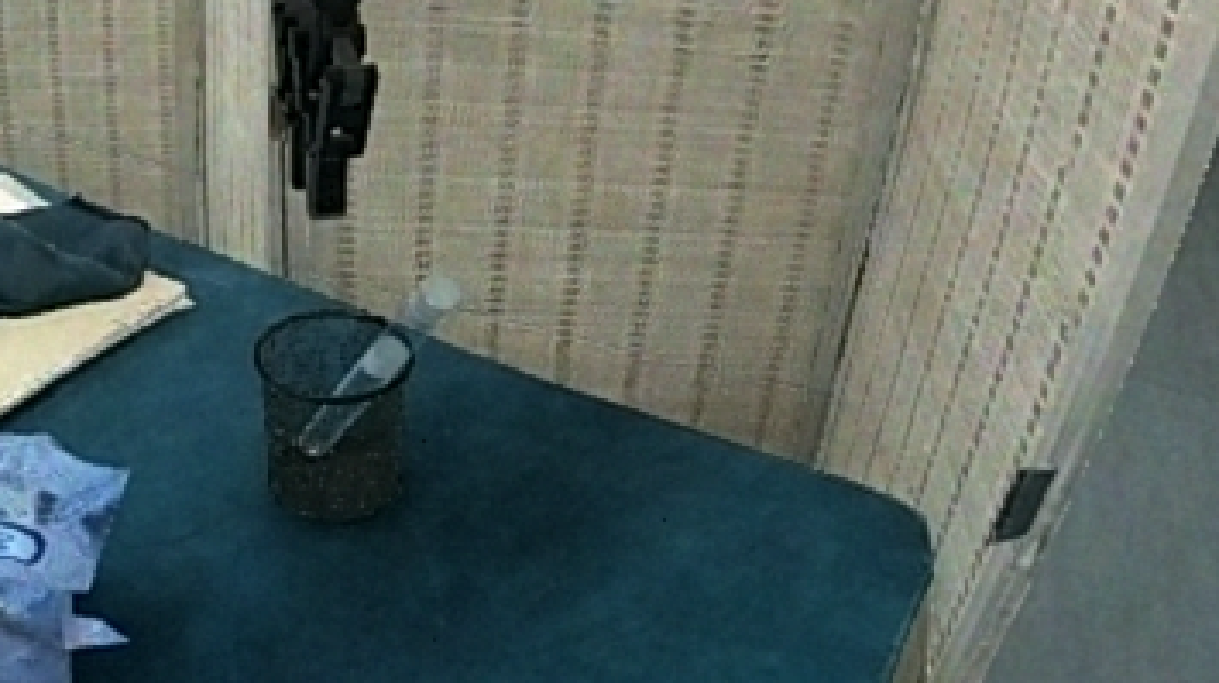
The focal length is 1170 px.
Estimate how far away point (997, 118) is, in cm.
69.8
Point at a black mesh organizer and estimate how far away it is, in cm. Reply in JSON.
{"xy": [321, 430], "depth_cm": 60.6}
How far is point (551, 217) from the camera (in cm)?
96.0
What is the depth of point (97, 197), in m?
1.360
